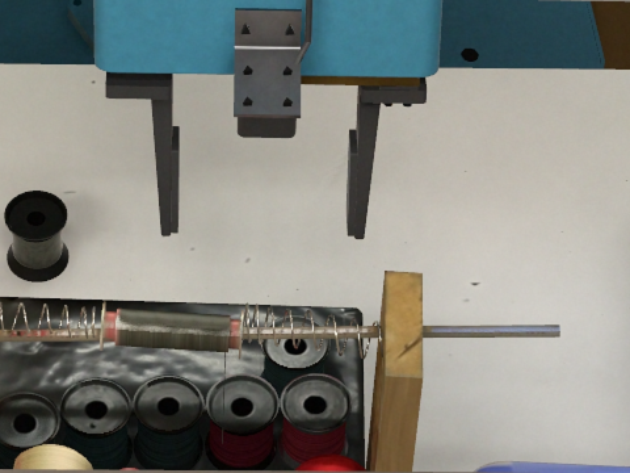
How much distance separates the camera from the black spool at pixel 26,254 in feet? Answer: about 4.8 feet
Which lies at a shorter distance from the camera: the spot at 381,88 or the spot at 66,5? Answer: the spot at 381,88
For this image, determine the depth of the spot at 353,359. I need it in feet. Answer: about 4.5 feet
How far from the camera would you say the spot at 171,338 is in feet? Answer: about 3.9 feet
